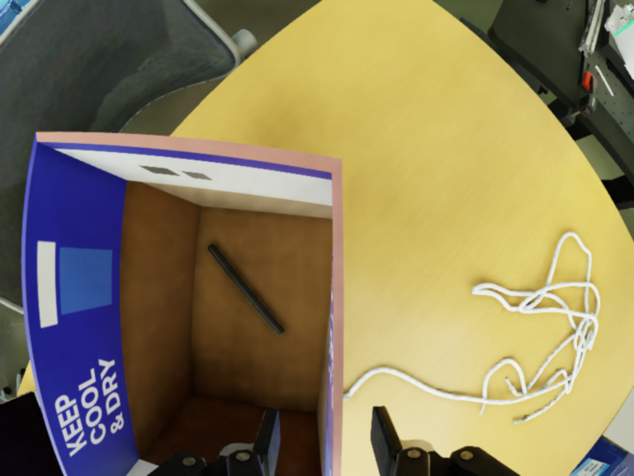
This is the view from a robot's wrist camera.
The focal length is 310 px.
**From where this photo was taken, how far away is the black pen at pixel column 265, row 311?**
31.5 cm.

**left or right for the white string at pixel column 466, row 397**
Right.

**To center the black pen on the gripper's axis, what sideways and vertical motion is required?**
5.9 cm to the left, then 1.3 cm up.

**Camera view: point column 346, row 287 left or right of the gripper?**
Right.

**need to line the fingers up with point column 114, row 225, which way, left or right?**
Left.

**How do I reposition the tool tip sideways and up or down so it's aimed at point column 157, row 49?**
19.2 cm to the left, then 31.2 cm up.

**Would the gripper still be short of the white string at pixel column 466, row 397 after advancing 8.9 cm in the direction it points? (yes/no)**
Yes.

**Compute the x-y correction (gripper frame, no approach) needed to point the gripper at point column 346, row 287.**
2.8 cm to the right, then 3.7 cm up.

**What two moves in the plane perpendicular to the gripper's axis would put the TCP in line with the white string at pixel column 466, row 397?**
18.6 cm to the right, then 11.2 cm down.

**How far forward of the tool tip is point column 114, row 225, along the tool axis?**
3.9 cm.

